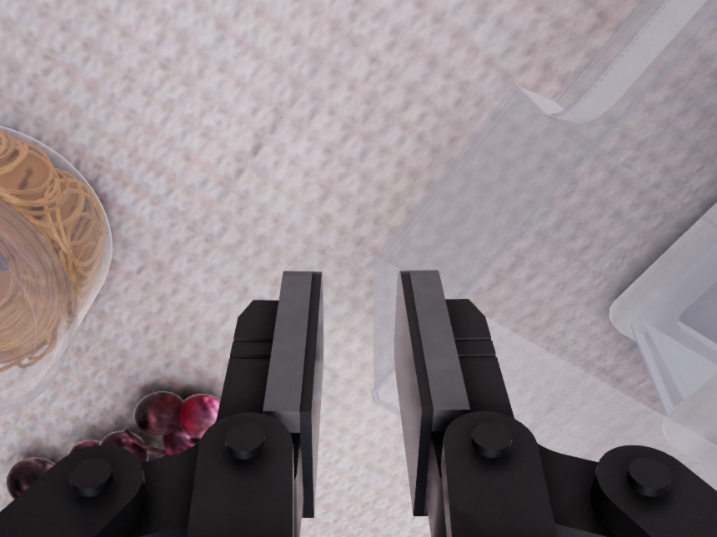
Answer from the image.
### Range to the spot at x=474, y=56?
Approx. 26.4 centimetres.

### I'd like the distance from the camera to the spot at x=446, y=335.
Approx. 12.4 centimetres.

### Which one is more in the foreground, the spot at x=279, y=126 or the spot at x=259, y=400?
The spot at x=259, y=400.

### which of the spot at x=606, y=523 and the spot at x=362, y=0 does the camera see from farther away
The spot at x=362, y=0.

### What's the range from the camera to the spot at x=166, y=51?
Approx. 26.0 centimetres.

